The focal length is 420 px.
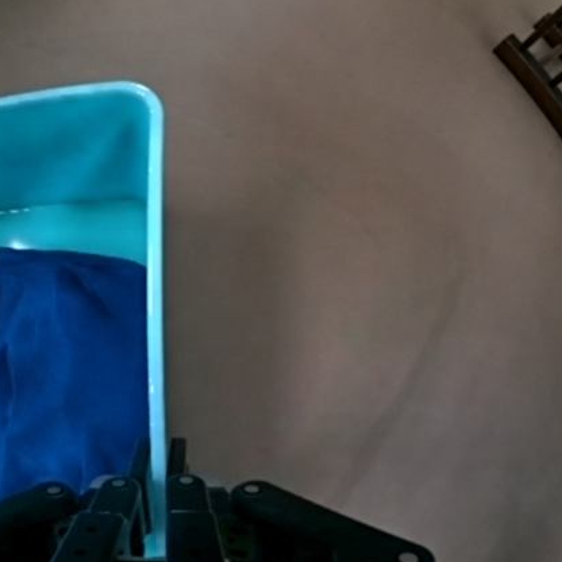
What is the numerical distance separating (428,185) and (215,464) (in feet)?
0.742

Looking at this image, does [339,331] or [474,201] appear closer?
[339,331]

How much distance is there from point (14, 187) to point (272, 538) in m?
0.205

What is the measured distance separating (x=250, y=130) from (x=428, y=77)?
15.5 cm

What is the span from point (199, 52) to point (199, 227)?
132 millimetres

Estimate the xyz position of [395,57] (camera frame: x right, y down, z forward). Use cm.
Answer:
(9.4, -17.4, 28.7)

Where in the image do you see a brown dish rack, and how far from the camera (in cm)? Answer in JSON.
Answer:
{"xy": [557, 107], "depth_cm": 29.4}

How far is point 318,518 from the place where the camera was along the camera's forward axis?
0.089m

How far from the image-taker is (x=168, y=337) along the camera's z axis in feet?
0.739

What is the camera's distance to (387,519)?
9.15 inches

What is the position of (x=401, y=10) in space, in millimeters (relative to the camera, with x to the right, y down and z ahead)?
(112, -234, 300)

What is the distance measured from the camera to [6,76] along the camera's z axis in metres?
0.232

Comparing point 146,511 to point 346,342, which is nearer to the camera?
point 146,511

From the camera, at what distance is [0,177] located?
17.2 centimetres

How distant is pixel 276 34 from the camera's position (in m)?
0.272

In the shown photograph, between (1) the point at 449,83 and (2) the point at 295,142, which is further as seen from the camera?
(1) the point at 449,83

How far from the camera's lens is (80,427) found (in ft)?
0.517

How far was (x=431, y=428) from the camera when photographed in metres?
0.246
